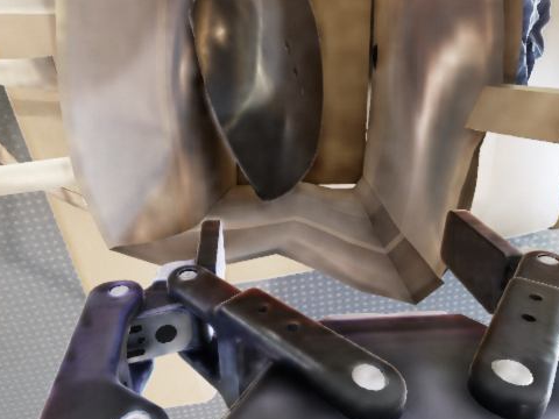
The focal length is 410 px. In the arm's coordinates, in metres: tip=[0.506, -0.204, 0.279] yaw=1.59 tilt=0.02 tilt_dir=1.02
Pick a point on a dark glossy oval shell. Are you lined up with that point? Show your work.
Dark glossy oval shell: at (238, 8)
Spot straight below the gripper: (271, 115)
Error right in the picture ≈ -0.027 m
Error up in the picture ≈ 0.089 m
Picture right, in the arm's axes = (cos(yaw), sin(yaw)) = (cos(1.59), sin(1.59)) = (-0.019, 1.000)
Picture up, in the arm's axes = (-sin(yaw), cos(yaw)) = (-1.000, -0.019)
Move = error right · picture right + error up · picture up = -0.027 · (-0.019, 1.000) + 0.089 · (-1.000, -0.019) = (-0.088, -0.029) m
Target = tip + move = (0.506, -0.204) + (-0.088, -0.029) = (0.418, -0.233) m
Length of the move = √((-0.088)² + (-0.029)²) = 0.093 m
Lined up (within 0.02 m)? 0.093 ≥ 0.02, so no
